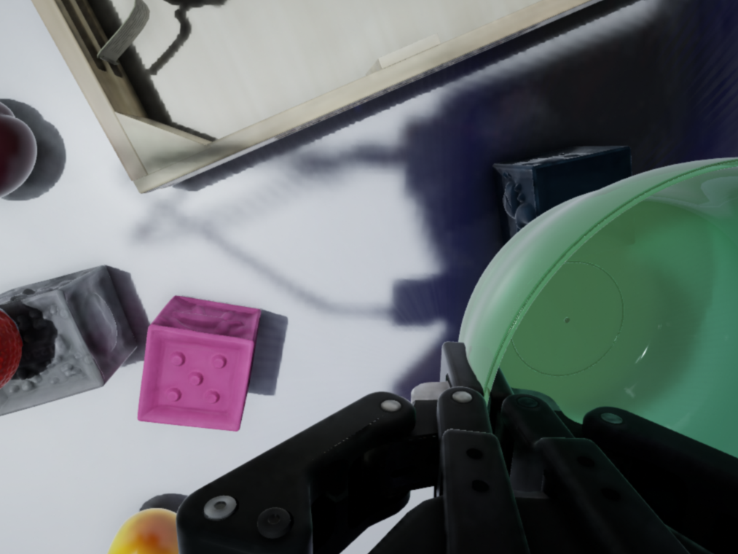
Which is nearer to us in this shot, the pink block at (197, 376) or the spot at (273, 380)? The pink block at (197, 376).
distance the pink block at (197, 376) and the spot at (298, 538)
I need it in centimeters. 19.4 centimeters.
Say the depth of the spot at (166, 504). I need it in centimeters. 32.9 centimeters.
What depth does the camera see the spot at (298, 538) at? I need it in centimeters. 7.6 centimeters.
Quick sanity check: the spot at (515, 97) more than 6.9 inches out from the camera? Yes.
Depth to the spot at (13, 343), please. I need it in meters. 0.213 meters.
